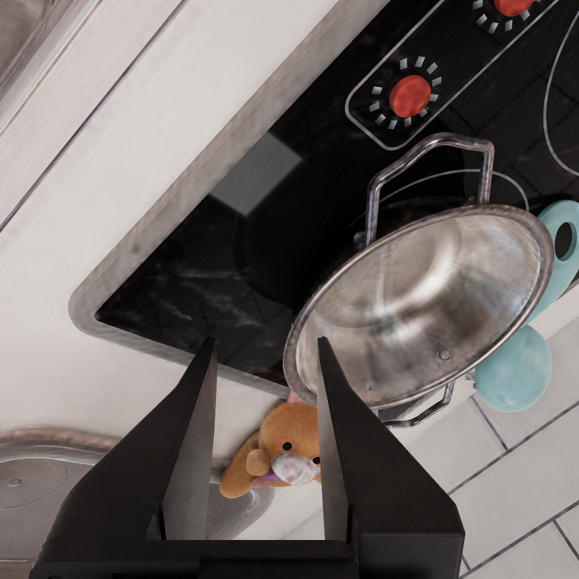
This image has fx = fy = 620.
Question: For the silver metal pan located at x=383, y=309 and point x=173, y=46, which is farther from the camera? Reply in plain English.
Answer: Farther: the silver metal pan located at x=383, y=309

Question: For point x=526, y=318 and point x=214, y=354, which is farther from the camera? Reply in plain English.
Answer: Farther: point x=526, y=318

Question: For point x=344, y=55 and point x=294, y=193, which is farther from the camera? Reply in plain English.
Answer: Farther: point x=294, y=193

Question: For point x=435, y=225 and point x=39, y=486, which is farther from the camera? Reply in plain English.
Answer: Farther: point x=39, y=486

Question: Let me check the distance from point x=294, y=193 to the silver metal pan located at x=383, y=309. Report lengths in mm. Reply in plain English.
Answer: approx 77 millimeters

